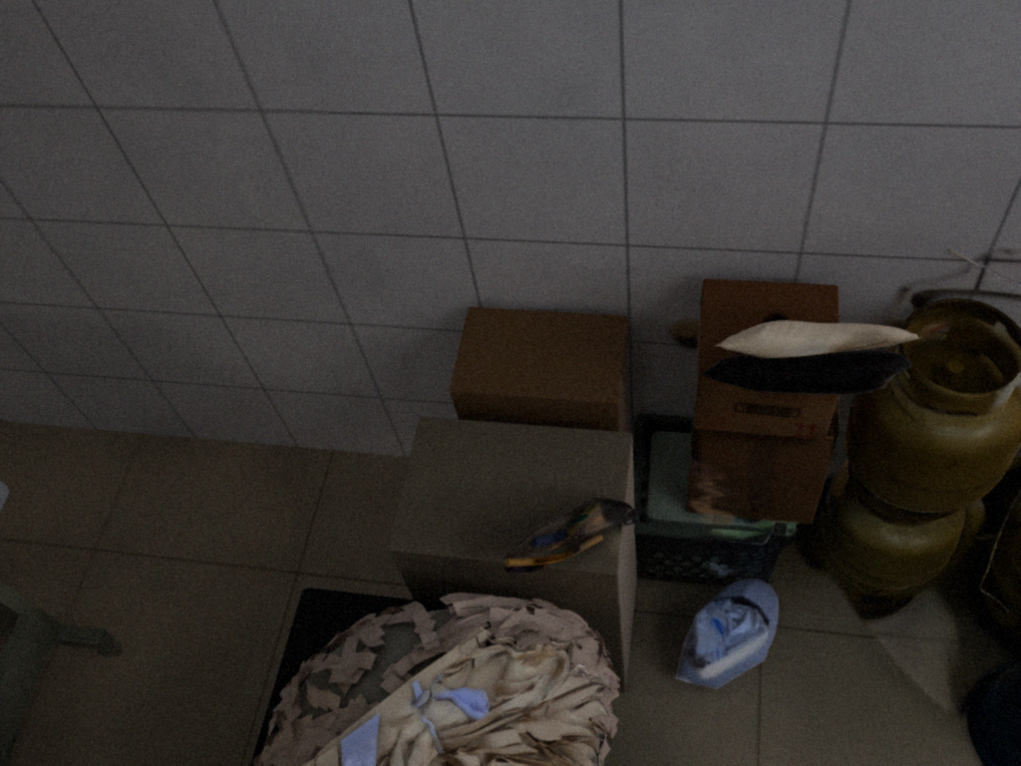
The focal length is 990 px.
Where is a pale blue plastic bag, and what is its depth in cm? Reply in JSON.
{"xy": [729, 626], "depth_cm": 224.6}
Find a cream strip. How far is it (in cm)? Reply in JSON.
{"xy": [534, 698], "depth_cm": 158.6}
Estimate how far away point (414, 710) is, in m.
1.578
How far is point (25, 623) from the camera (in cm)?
236.7
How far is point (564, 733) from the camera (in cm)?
164.1
